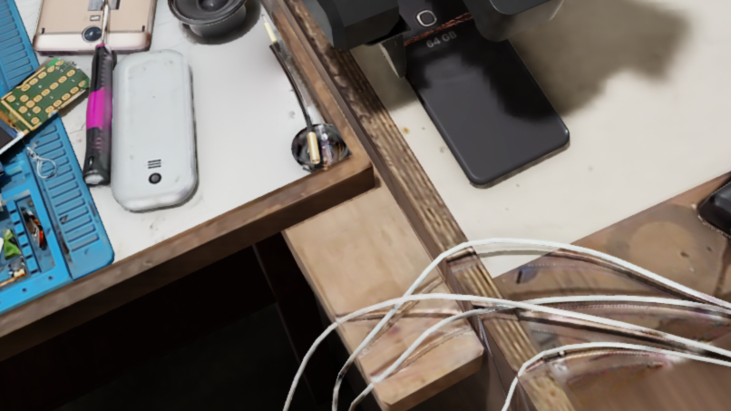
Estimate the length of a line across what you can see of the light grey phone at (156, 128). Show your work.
Real span ≈ 5.1 cm
Edges: (111, 131), (193, 127)
Span in pixels = sqrt((193 - 111)^2 + (131 - 127)^2) = 82 px
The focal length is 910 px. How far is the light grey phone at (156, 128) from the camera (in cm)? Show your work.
Depth = focal length * real span / span in pixels = 910 * 5.1 / 82 = 56.6 cm
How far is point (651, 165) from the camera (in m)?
0.57
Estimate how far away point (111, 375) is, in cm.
89.7
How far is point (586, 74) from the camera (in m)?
0.60
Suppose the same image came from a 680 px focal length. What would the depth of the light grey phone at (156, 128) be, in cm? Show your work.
Depth = focal length * real span / span in pixels = 680 * 5.1 / 82 = 42.3 cm
